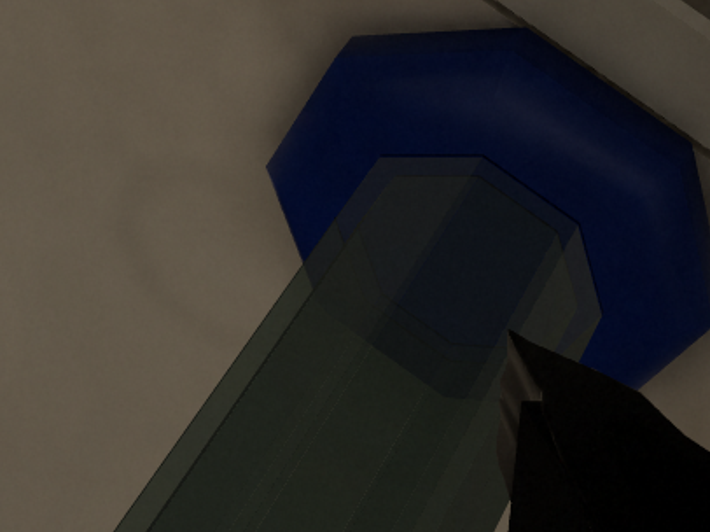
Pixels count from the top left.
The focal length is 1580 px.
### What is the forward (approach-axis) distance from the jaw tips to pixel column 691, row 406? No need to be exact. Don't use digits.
nine centimetres

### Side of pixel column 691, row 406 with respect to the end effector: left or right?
right

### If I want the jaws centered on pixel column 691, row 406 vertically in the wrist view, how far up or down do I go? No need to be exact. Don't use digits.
down by six centimetres

